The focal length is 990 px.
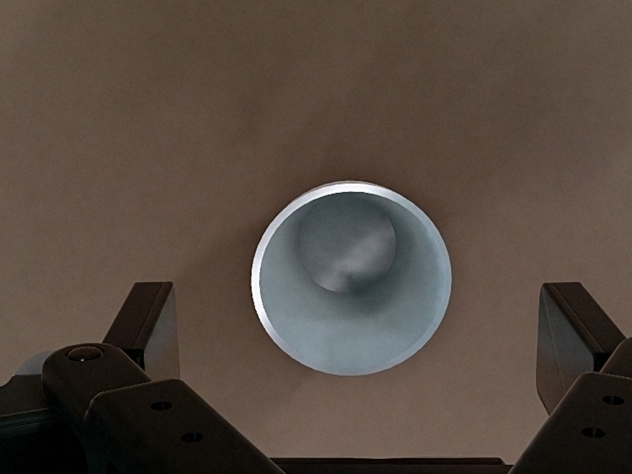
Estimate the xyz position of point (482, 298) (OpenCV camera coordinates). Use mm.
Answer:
(45, 17, 267)

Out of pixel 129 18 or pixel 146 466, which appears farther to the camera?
pixel 129 18

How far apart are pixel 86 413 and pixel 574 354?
78 millimetres

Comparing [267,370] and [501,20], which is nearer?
[501,20]

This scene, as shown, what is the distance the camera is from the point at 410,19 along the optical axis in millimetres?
249

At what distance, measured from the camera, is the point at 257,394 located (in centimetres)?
27.3

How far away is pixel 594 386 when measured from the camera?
115 mm

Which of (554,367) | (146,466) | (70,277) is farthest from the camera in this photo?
(70,277)

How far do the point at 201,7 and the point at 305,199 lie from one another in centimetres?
6.2

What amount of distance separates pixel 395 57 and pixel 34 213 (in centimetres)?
10.3

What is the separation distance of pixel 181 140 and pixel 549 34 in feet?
0.320

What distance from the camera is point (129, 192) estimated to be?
259mm

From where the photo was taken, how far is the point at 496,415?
10.83 inches

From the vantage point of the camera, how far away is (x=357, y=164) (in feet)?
0.846

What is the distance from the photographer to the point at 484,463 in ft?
0.375

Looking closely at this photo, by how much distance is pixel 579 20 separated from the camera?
249 mm

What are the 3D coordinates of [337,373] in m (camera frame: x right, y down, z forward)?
(0.005, 0.032, 0.231)

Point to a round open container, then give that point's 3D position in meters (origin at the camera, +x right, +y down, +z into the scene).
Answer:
(316, 285), at (0.000, 0.013, 0.260)
